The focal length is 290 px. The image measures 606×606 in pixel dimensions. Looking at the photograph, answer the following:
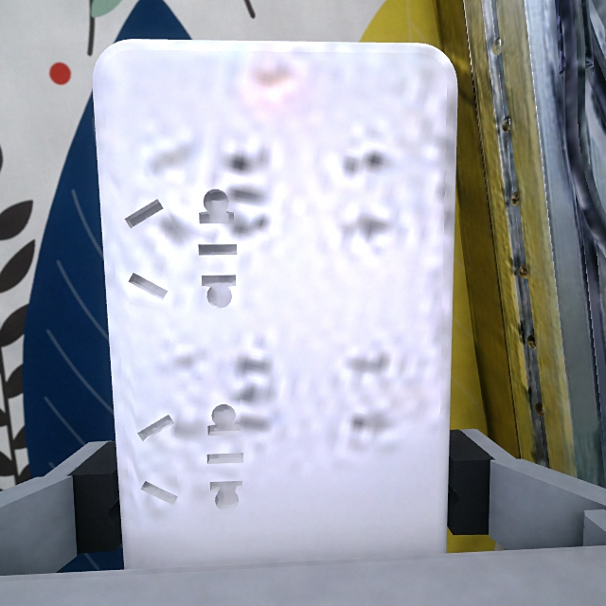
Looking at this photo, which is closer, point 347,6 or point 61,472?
point 61,472

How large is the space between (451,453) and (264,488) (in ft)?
0.145

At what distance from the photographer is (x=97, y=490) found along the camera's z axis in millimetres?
64

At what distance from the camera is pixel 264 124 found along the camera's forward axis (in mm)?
59

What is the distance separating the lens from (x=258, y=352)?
0.204 ft

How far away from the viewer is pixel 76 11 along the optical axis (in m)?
0.200

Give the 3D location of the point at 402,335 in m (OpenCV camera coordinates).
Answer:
(0.021, 0.007, 0.063)

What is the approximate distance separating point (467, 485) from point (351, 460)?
28mm

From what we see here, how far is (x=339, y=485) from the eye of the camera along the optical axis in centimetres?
6.5

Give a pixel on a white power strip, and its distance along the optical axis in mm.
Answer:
(294,346), 62 mm

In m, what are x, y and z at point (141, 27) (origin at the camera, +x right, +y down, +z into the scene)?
(-0.110, -0.188, 0.201)

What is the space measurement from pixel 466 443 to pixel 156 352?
0.077m

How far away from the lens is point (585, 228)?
5.78 inches

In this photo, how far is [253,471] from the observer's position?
0.064m

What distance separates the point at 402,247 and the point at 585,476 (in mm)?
183

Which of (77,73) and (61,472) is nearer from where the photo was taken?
(61,472)

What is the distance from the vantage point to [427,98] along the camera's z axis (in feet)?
0.195

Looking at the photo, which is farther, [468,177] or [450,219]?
[468,177]
